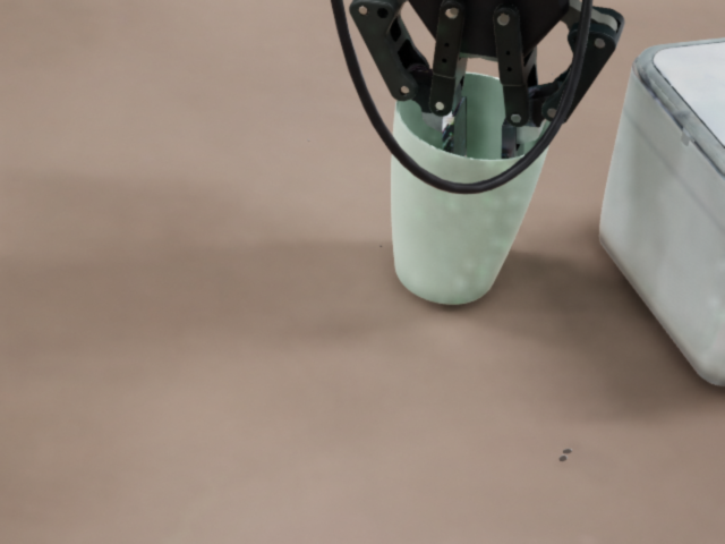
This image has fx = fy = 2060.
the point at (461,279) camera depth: 107 centimetres
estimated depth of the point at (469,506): 97 centimetres
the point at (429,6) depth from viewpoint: 101 centimetres
